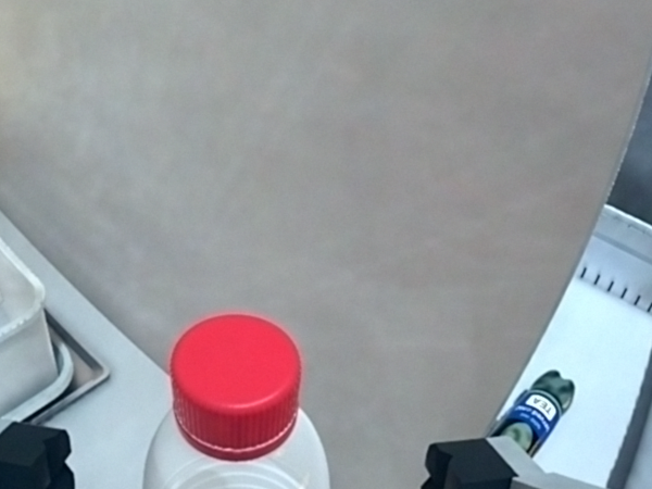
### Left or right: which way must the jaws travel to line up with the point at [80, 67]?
left

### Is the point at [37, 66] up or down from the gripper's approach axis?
up

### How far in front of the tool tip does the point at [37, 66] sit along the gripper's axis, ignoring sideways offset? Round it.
approx. 25 cm

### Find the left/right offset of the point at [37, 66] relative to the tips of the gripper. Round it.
left 15 cm

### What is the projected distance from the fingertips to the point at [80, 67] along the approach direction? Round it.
approx. 21 cm

